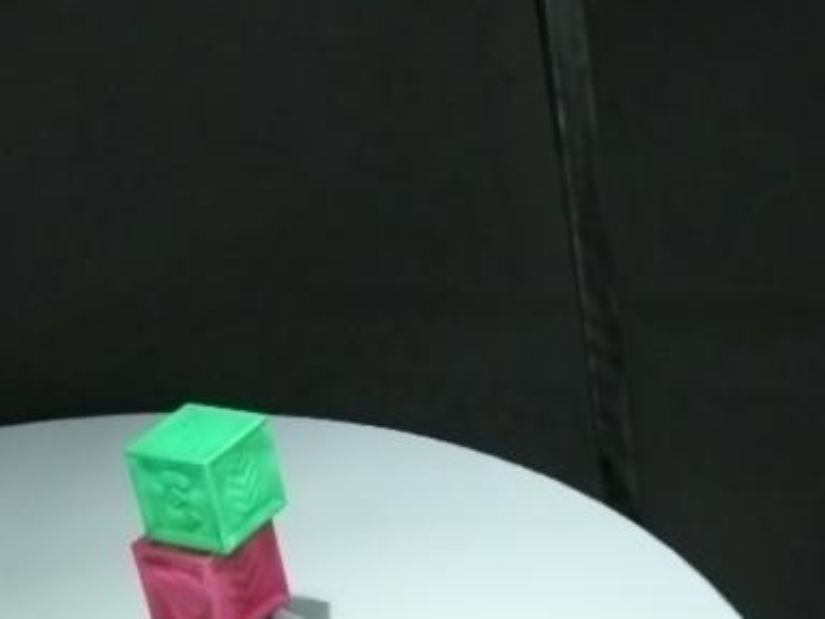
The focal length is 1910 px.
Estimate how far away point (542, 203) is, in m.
1.440
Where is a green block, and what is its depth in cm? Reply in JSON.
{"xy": [192, 482], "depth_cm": 95.6}
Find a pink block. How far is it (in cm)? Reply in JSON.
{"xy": [172, 594], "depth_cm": 99.4}
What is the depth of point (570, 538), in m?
1.137
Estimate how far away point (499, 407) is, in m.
1.524
